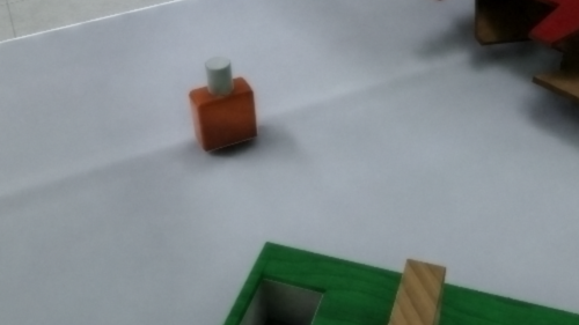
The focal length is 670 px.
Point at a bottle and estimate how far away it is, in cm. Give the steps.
Location: (235, 101)
Endpoints: (215, 56), (229, 144)
Size in pixels = √((229 - 215)² + (144 - 56)²) = 89 px
True size ≈ 3.6 cm
Depth = focal length · true size / size in pixels = 670 · 3.6 / 89 = 27.1 cm
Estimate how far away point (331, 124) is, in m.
0.280
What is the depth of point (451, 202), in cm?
23.6
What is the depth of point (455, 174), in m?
0.249
